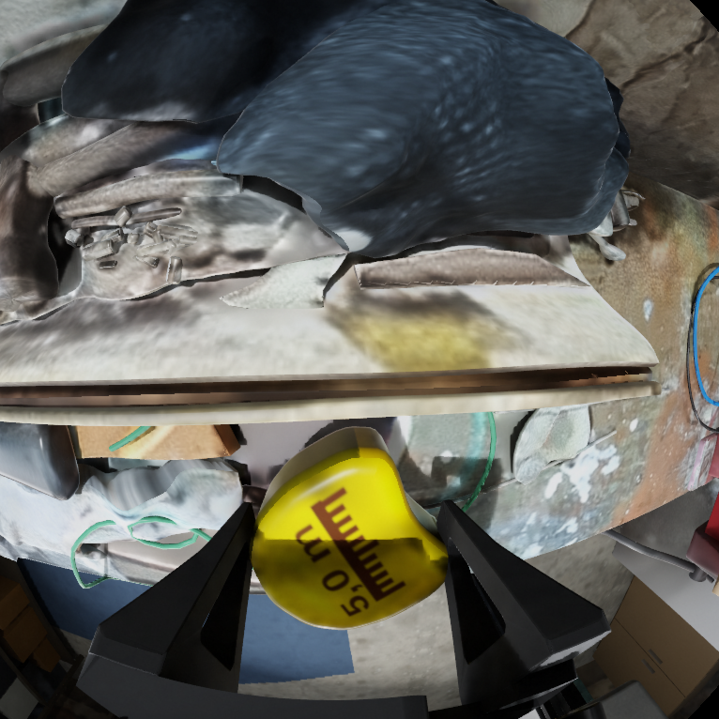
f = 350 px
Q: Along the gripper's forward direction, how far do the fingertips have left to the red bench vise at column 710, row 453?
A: That'd be 36 mm.
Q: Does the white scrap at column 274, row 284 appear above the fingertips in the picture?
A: Yes.
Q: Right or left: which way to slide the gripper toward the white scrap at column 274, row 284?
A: It's left for the white scrap at column 274, row 284.
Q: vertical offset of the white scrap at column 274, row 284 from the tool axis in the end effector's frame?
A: The gripper should go 77 mm up.
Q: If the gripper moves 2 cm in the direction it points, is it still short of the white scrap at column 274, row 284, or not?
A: yes
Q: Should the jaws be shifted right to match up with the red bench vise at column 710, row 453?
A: yes
